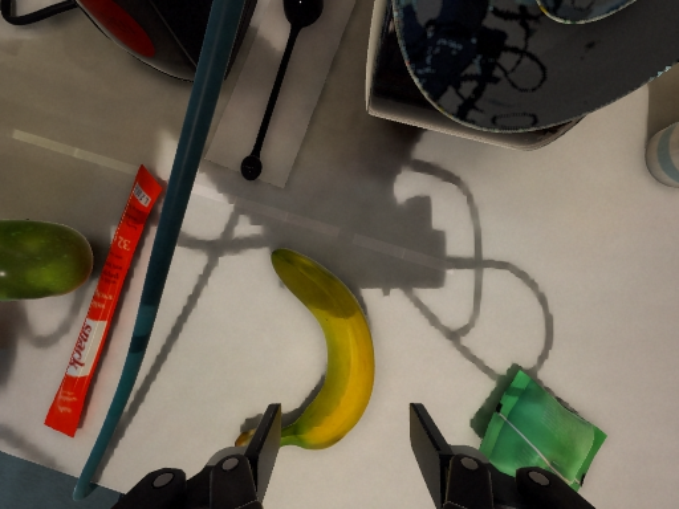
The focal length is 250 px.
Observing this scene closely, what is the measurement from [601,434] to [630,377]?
59 mm

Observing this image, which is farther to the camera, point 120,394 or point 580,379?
point 580,379

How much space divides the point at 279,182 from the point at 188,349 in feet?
0.595

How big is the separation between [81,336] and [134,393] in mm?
71

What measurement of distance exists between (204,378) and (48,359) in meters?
0.152

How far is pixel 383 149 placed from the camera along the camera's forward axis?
0.786 feet

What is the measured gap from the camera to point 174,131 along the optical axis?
9.58 inches

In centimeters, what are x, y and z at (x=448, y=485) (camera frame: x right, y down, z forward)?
(3.3, 7.0, 7.4)

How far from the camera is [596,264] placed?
23.2 centimetres

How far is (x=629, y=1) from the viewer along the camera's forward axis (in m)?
0.077

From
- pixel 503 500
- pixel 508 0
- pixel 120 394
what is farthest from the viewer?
pixel 120 394

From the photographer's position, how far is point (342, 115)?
9.52 inches

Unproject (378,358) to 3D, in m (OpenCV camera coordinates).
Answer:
(0.037, 0.098, 0.231)

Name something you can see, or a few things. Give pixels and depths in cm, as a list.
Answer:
- black scoop [301,15]: 23.4 cm
- blue cable [185,158]: 9.1 cm
- red long packet [137,218]: 22.7 cm
- translucent rectangular sheet [308,62]: 24.2 cm
- banana [348,341]: 19.6 cm

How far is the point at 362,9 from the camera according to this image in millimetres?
246

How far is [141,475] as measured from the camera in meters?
0.230

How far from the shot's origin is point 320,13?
24.3 cm
